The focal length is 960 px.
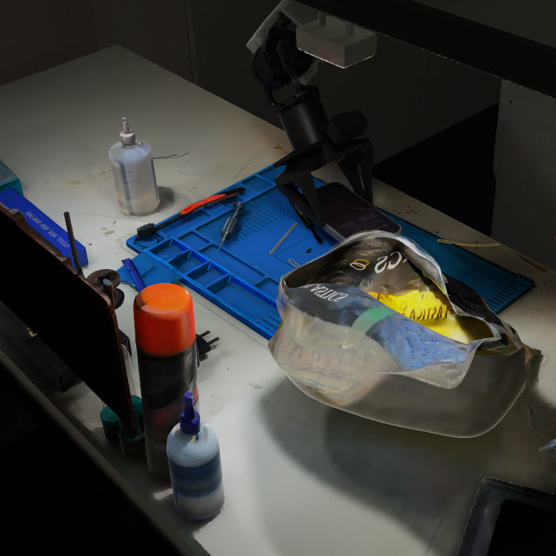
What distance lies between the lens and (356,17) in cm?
43.3

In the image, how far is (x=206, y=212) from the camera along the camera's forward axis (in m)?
1.333

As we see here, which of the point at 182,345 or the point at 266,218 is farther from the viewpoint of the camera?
the point at 266,218

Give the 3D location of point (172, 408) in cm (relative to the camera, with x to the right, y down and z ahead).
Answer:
(-9.9, 12.1, 89.4)

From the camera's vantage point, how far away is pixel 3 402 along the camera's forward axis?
1982 millimetres

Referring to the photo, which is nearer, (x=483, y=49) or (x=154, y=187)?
(x=483, y=49)

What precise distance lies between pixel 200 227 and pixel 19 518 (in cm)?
89.0

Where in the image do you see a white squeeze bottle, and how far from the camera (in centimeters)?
(139, 196), 132.4 centimeters

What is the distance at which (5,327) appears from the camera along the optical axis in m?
1.134

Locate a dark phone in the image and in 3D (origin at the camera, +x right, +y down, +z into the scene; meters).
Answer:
(530, 536), at (0.224, 0.229, 0.866)

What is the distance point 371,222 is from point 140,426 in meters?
0.425

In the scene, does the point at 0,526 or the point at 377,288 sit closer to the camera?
the point at 377,288

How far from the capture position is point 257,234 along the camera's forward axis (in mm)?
1293

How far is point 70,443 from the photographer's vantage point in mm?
1406

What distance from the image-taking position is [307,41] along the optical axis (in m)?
0.759

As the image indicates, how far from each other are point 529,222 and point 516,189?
0.053m

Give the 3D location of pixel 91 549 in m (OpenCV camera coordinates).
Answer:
(-0.354, 0.517, 1.818)

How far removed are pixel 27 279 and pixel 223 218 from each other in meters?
0.411

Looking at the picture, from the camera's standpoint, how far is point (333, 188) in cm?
128.6
